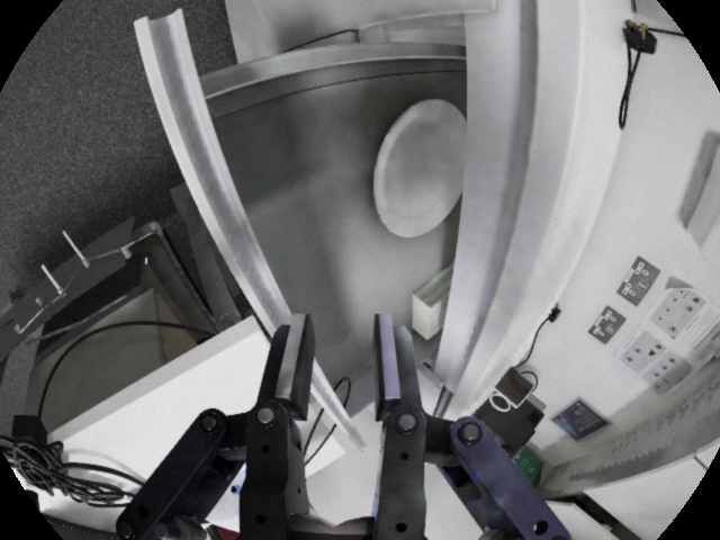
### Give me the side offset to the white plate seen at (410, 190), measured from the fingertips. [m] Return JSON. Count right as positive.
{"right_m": 0.073}

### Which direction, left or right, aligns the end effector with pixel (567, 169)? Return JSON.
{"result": "right"}

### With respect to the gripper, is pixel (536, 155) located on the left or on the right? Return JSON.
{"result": "right"}

